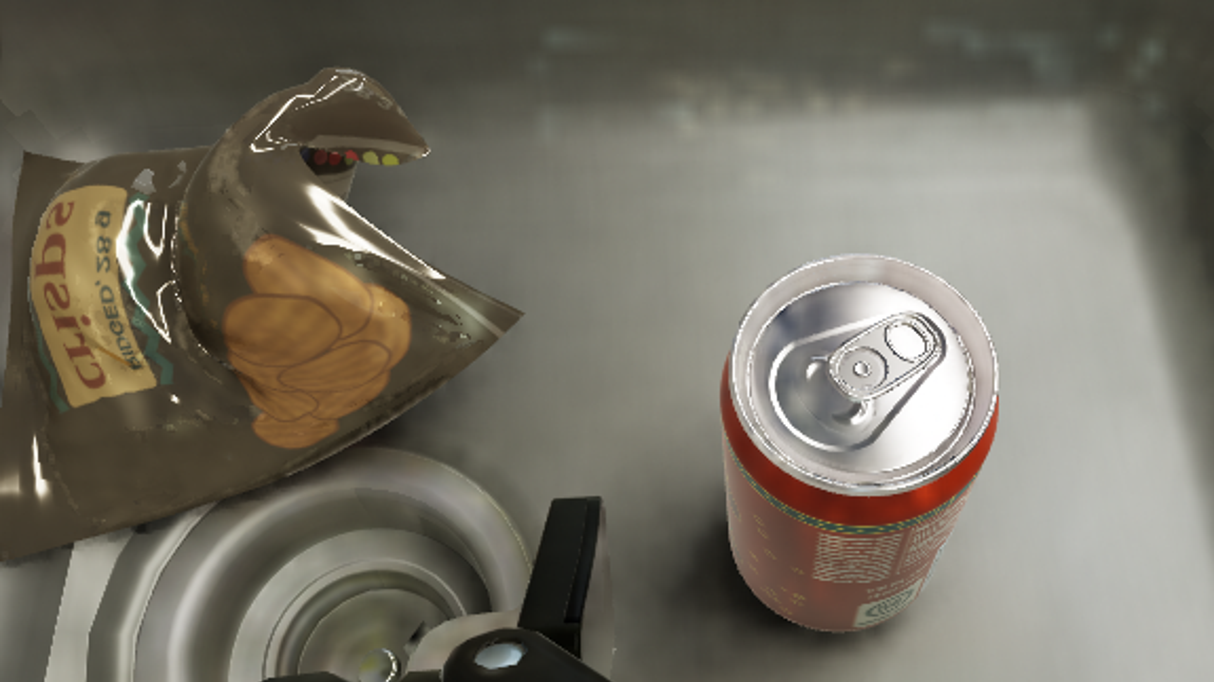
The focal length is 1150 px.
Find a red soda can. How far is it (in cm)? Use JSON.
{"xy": [822, 431], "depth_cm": 22.6}
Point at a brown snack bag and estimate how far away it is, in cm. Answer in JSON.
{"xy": [140, 370], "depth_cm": 31.4}
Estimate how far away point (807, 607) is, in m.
0.287
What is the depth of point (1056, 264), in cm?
35.8
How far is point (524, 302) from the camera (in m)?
0.360
